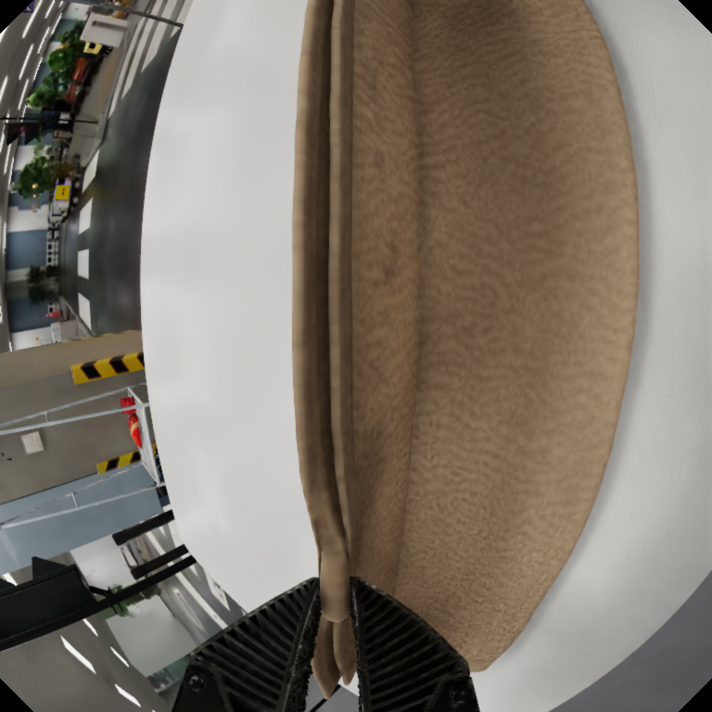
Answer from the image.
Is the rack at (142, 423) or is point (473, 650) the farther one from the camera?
The rack at (142, 423)

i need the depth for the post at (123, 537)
About 131.8 cm

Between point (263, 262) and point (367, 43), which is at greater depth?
Point (263, 262)

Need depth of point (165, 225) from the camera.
About 30.5 cm

